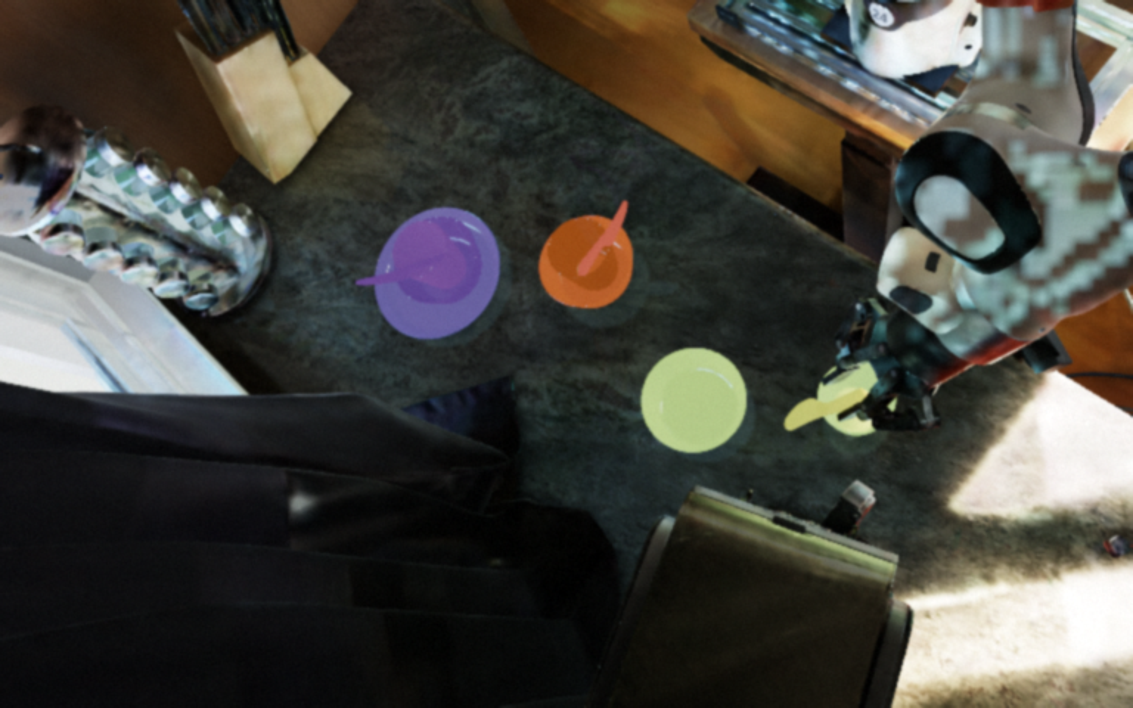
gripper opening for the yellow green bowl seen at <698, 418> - 11.8 centimetres.
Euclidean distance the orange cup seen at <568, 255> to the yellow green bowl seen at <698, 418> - 26.0 centimetres.
